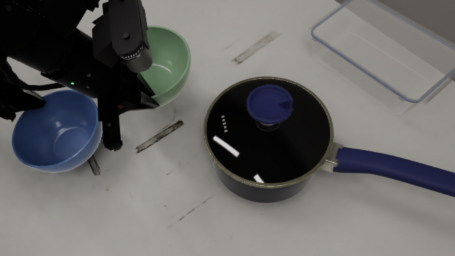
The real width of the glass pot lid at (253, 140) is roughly 16.7 cm.
